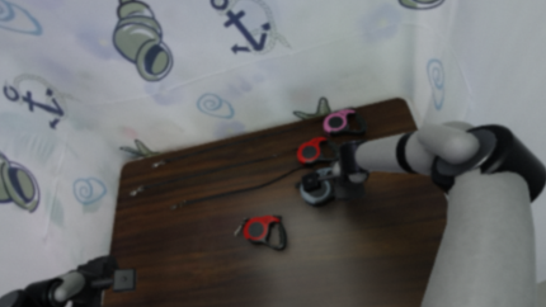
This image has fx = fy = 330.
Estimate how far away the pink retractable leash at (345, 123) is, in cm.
95.2
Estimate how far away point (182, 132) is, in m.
1.121
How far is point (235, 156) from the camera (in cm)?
108.7
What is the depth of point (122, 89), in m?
0.946
